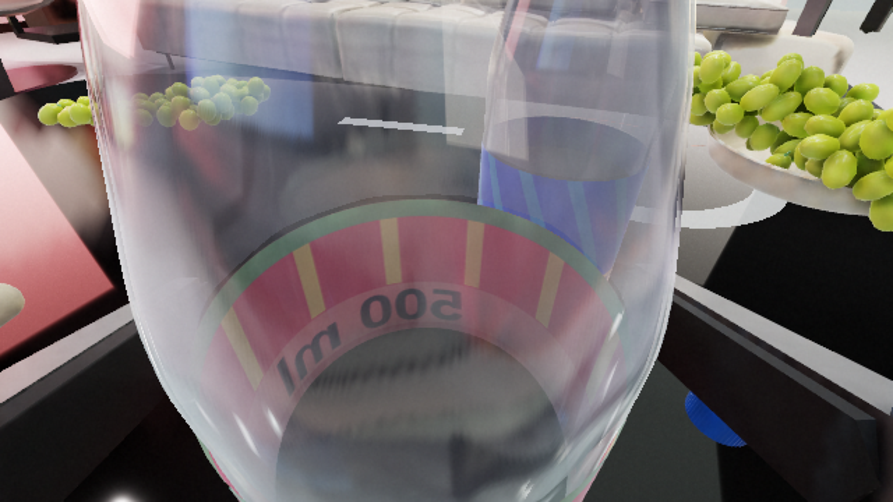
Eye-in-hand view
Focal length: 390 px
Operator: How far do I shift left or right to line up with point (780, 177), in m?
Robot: 0.32 metres to the right to line up with point (780, 177).
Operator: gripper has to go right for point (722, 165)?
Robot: Yep
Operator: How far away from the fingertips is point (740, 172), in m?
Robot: I'd put it at 0.42 metres.
